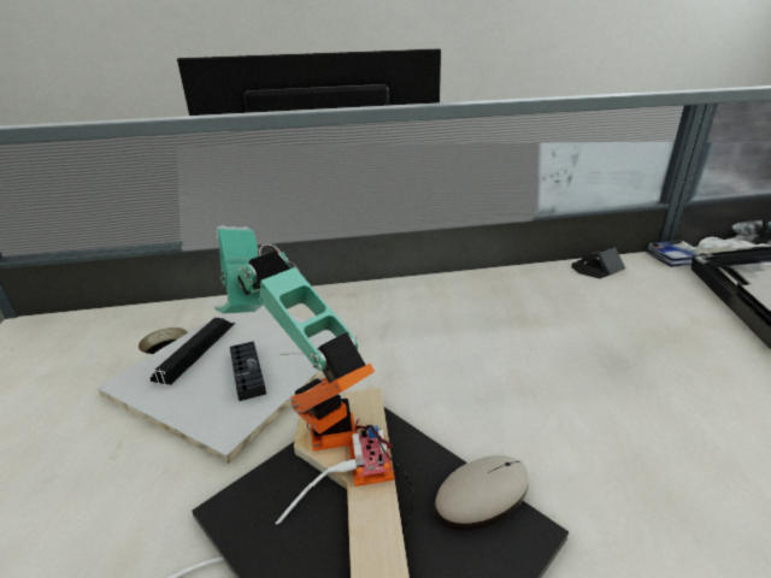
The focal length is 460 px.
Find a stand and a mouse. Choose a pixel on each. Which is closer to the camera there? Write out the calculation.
Stand: pixel (595, 266), depth ≈ 97.1 cm
Mouse: pixel (492, 485), depth ≈ 46.6 cm
Comparison: 46.6 < 97.1
Closer: mouse
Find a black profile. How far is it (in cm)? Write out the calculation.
Pixel: (210, 337)
Edge pixels: (156, 383), (224, 319)
Apparent size = sqrt((224 - 156)^2 + (383 - 319)^2) = 93 px
True size ≈ 15.0 cm
Distance from the camera = focal length * true size / apparent size = 460 * 15.0 / 93 = 74.2 cm
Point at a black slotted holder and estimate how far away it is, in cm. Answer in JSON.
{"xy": [254, 387], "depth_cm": 62.9}
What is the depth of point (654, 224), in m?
1.032
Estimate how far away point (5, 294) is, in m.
0.857
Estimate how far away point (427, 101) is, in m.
1.019
